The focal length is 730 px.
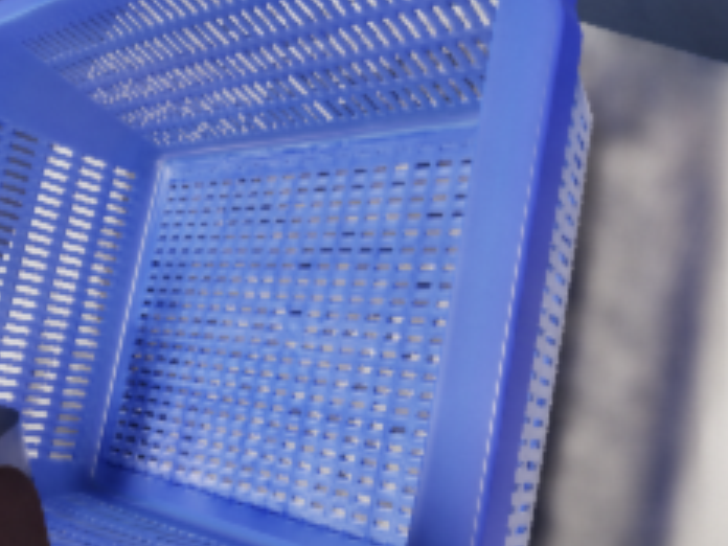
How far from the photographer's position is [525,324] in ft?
0.500

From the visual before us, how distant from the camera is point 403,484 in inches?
10.97

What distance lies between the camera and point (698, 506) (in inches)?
8.32

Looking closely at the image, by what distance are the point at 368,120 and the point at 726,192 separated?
0.159 m

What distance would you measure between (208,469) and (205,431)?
19 millimetres

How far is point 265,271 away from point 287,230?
0.023m

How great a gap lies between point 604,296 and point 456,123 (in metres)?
0.102

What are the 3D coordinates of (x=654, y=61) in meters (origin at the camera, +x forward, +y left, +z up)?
(0.268, -0.108, 0.076)

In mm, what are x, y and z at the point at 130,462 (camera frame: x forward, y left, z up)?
(394, 122, -103)

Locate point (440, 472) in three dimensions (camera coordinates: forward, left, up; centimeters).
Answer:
(15.0, -1.7, -4.3)

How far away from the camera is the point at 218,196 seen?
0.406 metres

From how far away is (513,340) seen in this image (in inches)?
5.88

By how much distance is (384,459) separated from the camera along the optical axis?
28.8cm

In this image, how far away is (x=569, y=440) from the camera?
245mm

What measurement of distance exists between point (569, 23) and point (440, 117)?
0.486 ft

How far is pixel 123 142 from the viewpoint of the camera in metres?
0.435

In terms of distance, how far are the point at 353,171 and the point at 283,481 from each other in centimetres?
14.4

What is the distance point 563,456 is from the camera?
245 mm
